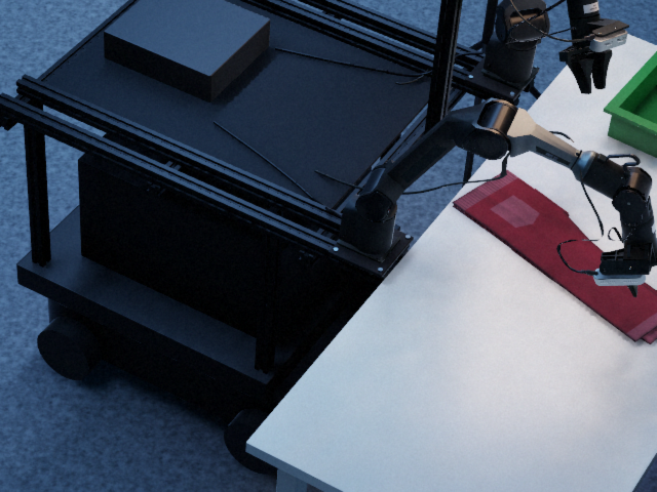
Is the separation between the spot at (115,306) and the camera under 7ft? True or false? False
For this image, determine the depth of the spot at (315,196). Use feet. About 11.8ft
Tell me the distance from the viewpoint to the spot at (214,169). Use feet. About 11.9ft
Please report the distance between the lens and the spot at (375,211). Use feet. About 11.0ft
